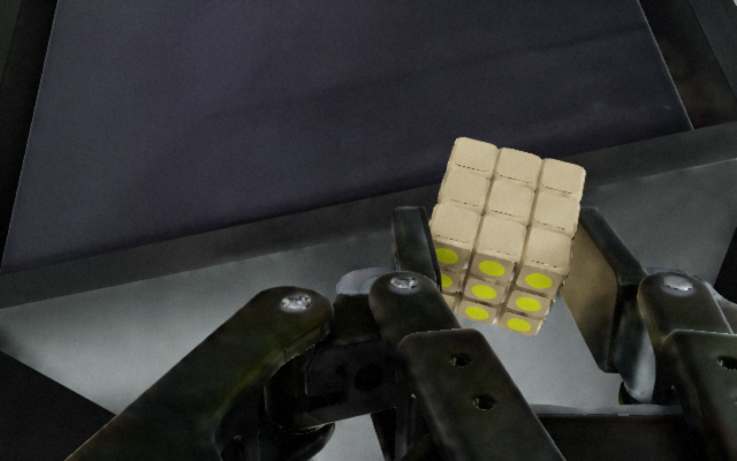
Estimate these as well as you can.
Question: I want the one farther from the camera, the puzzle cube near 514,284 or the point at 729,61.
Answer: the point at 729,61

Question: How long would a straight line from the puzzle cube near 514,284 to the point at 187,151 be?
Answer: 225mm

Question: Say the depth of the point at 472,331.
Answer: 100mm

Question: Work out how far the point at 643,29 is from the point at 729,61.
Answer: 45mm

Question: Estimate the distance between the camera and the point at 483,410.
Answer: 84mm

Question: If I'm looking through this camera, how far away is the point at 279,441?
Answer: 119mm

Question: Depth of the point at 187,151 from the viewer?
Answer: 342mm

